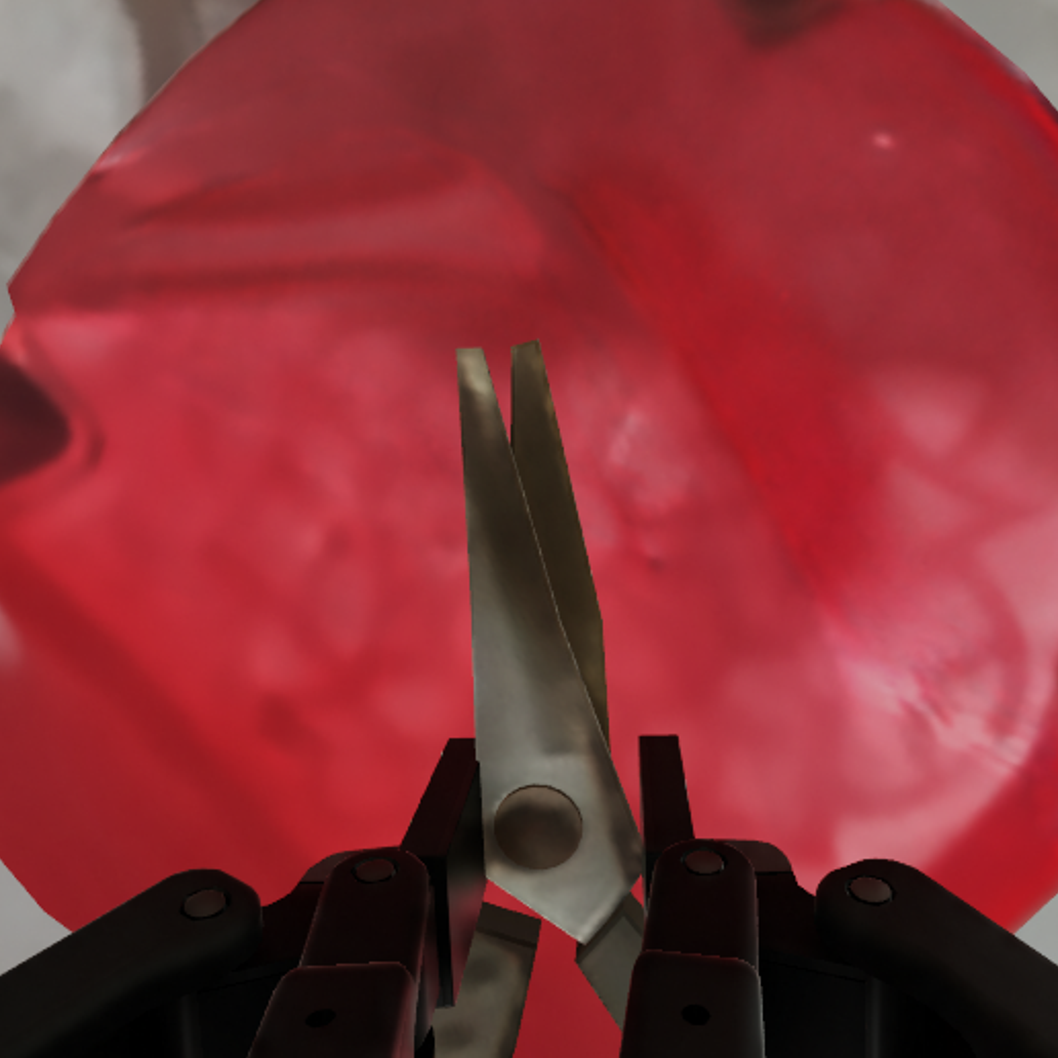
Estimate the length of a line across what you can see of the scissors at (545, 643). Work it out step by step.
Actual span ≈ 9.4 cm
Endpoints: (522, 344), (569, 934)
Apparent span = √((569 - 522)² + (934 - 344)²) = 592 px
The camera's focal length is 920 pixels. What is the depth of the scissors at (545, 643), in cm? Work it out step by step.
Distance = focal length × actual span / apparent span = 920 × 9.4 / 592 = 14.6 cm
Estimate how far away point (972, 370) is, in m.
0.24
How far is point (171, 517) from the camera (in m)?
0.25
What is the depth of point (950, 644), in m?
0.25
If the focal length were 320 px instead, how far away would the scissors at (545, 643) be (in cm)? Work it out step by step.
Distance = focal length × actual span / apparent span = 320 × 9.4 / 592 = 5.1 cm
